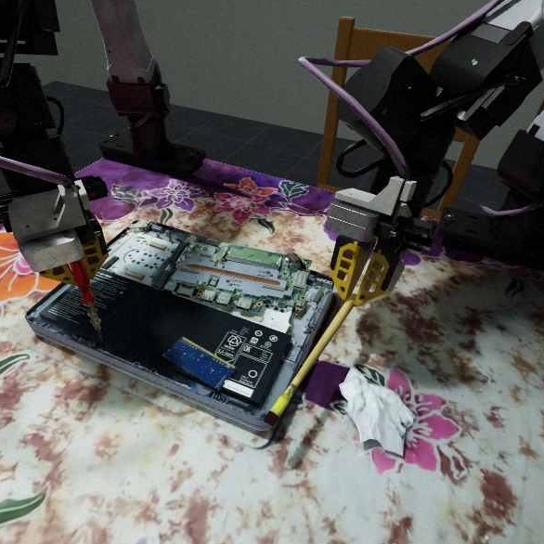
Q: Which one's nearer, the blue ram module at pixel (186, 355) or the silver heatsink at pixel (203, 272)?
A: Between the blue ram module at pixel (186, 355) and the silver heatsink at pixel (203, 272), the one closer to the camera is the blue ram module.
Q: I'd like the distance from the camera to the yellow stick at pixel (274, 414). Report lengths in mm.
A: The picture puts the yellow stick at pixel (274, 414) at a depth of 326 mm.
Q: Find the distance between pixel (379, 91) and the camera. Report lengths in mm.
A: Pixel (379, 91) appears at a camera distance of 333 mm.
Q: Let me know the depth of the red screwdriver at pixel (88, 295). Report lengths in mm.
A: Along the camera's viewing axis, the red screwdriver at pixel (88, 295) is 392 mm out.
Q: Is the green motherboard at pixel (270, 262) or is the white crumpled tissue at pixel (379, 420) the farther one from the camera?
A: Depth comparison of the green motherboard at pixel (270, 262) and the white crumpled tissue at pixel (379, 420): the farther is the green motherboard.
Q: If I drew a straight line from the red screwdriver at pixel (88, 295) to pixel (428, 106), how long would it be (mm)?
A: Measured in 3D, the distance from the red screwdriver at pixel (88, 295) to pixel (428, 106) is 370 mm.
